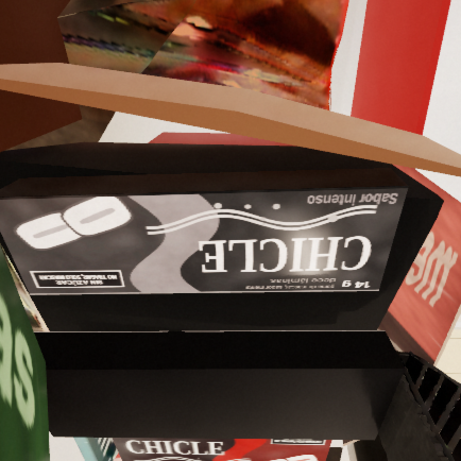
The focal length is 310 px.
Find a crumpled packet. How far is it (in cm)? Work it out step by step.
Pixel: (123, 20)
Opposite edges: (57, 17), (171, 32)
Apparent size = √((171 - 57)² + (32 - 17)²) = 115 px
Real size ≈ 3.3 cm
Distance = focal length × real size / apparent size = 310 × 3.3 / 115 = 8.9 cm
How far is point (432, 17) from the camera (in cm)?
8.5
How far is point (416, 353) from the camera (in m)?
0.108
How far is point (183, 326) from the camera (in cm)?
11.4
